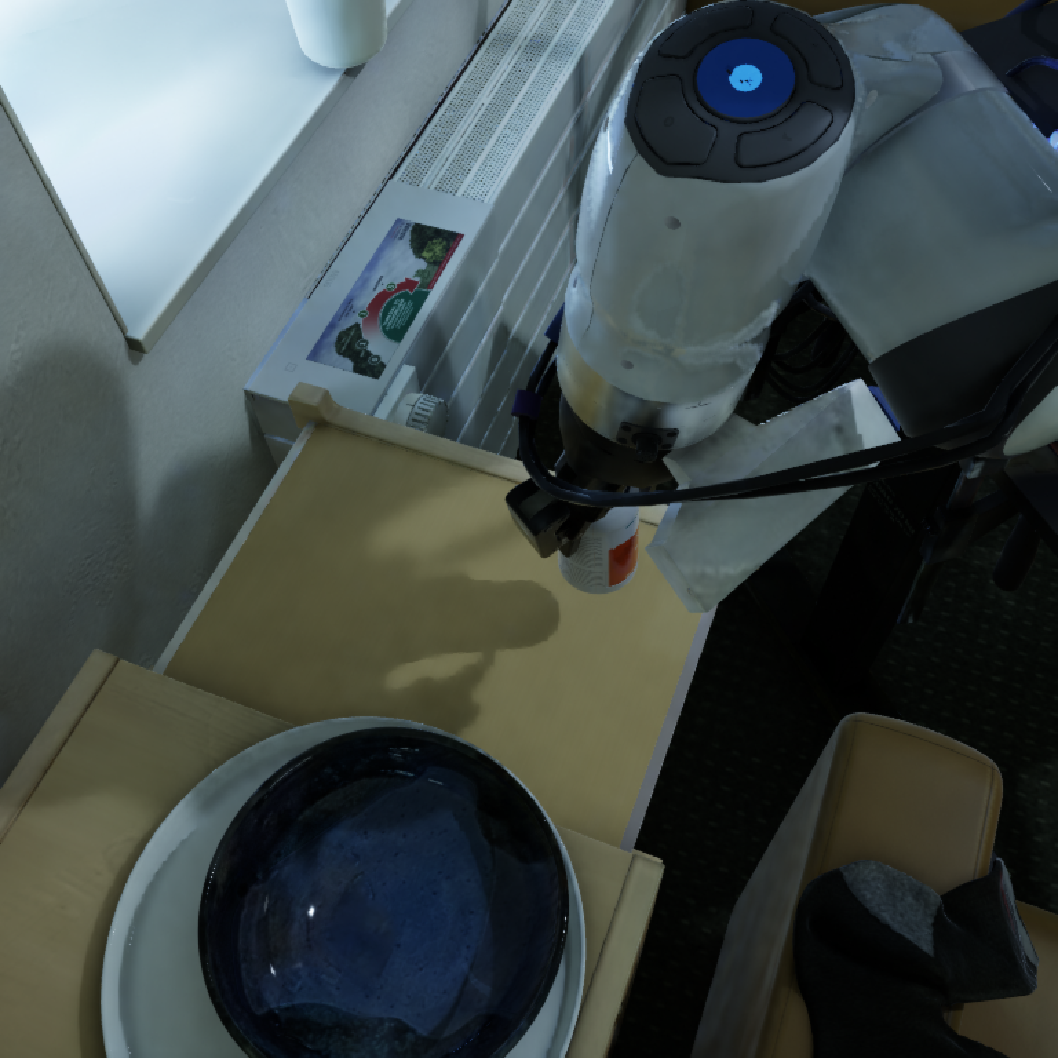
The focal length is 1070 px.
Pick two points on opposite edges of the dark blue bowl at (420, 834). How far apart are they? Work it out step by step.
Actual size: about 18.8 cm
Opposite edges: (202, 891), (568, 891)
Size in the image = 568 - 202 = 366 px
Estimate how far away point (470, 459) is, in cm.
82.4
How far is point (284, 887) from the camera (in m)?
0.589
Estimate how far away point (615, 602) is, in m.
0.757
